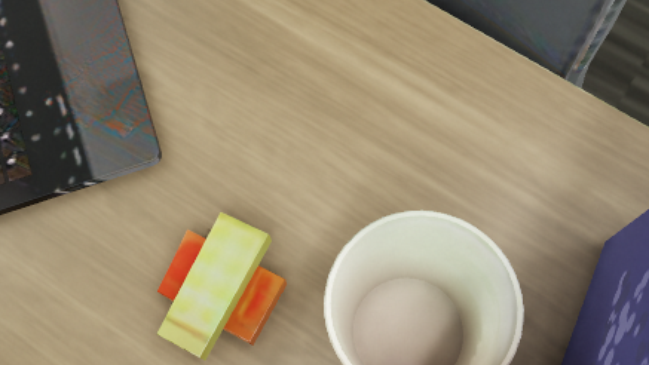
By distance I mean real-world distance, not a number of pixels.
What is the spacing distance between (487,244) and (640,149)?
187mm

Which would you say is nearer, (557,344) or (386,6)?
(557,344)

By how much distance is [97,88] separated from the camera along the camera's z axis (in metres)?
0.526

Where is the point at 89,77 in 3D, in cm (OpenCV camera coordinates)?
(-15.9, -7.1, 52.9)

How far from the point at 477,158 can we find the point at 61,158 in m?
0.272

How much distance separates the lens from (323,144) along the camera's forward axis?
51.9cm

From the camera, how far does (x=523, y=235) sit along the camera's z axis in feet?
1.627

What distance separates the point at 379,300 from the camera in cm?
48.1

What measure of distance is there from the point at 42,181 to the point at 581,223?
347 mm

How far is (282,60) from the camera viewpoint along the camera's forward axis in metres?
0.539

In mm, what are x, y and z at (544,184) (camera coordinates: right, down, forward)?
(141, 1, 506)

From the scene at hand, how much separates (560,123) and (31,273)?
357mm

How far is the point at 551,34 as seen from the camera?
0.528 meters

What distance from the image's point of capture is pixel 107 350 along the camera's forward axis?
0.482 meters

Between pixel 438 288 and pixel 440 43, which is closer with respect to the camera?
pixel 438 288

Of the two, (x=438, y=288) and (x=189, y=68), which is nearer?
(x=438, y=288)

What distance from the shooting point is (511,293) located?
378 mm

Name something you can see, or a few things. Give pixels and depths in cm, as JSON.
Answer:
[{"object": "toy block", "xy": [229, 270], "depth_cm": 45.9}, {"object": "white cup", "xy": [413, 278], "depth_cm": 48.3}]
